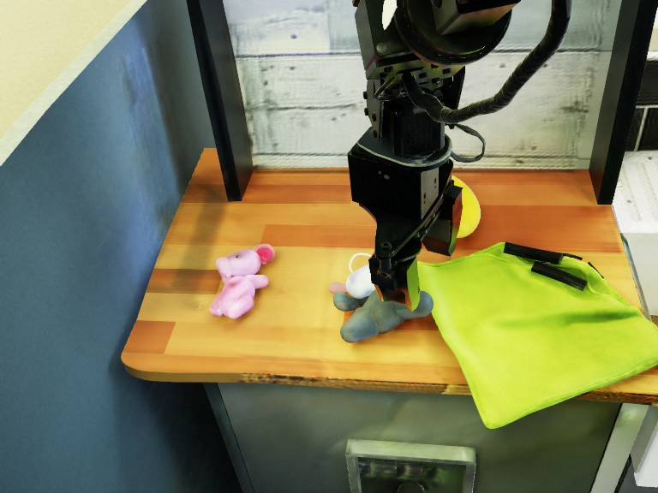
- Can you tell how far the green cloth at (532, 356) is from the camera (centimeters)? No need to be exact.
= 45
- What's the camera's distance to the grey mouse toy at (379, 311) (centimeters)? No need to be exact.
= 48
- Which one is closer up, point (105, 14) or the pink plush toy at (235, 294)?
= pink plush toy at (235, 294)
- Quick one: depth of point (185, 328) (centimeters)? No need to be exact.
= 51
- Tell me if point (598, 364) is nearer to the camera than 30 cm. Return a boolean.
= false
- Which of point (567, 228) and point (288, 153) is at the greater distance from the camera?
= point (288, 153)
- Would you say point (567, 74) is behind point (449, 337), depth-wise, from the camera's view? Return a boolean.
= true
